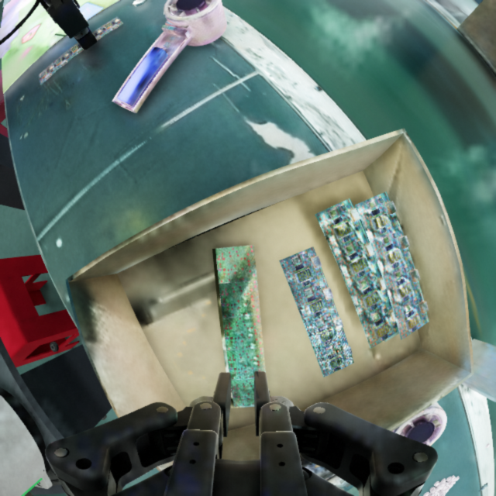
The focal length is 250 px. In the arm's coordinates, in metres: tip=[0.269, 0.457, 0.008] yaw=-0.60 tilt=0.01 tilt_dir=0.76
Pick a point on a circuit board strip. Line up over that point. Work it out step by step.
Circuit board strip: pixel (232, 308)
Where the gripper would land: (243, 351)
Gap right in the picture ≈ -0.009 m
Gap up in the picture ≈ 0.038 m
Picture right, in the arm's axes = (cos(yaw), sin(yaw)) = (cos(-0.60), sin(-0.60)) = (0.825, -0.565)
Picture up, in the arm's axes = (-sin(yaw), cos(yaw)) = (0.565, 0.825)
Move = gap right × picture right + gap up × picture up = -0.009 × (0.825, -0.565) + 0.038 × (0.565, 0.825) = (0.014, 0.036) m
Goal = tip + move = (0.269, 0.457) + (0.014, 0.036) = (0.283, 0.493) m
Length of the move = √(0.014² + 0.036²) = 0.039 m
Lined up before moving (within 0.02 m)? 0.039 ≥ 0.02, so no
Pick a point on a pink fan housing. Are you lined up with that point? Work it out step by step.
Pink fan housing: pixel (187, 26)
Where the gripper would land: (243, 351)
Gap right in the picture ≈ -0.055 m
Gap up in the picture ≈ 0.302 m
Picture right, in the arm's axes = (cos(yaw), sin(yaw)) = (cos(-0.60), sin(-0.60)) = (0.825, -0.565)
Picture up, in the arm's axes = (-sin(yaw), cos(yaw)) = (0.565, 0.825)
Move = gap right × picture right + gap up × picture up = -0.055 × (0.825, -0.565) + 0.302 × (0.565, 0.825) = (0.125, 0.280) m
Goal = tip + move = (0.269, 0.457) + (0.125, 0.280) = (0.394, 0.737) m
Length of the move = √(0.125² + 0.280²) = 0.307 m
Lined up (within 0.02 m)? 0.307 ≥ 0.02, so no
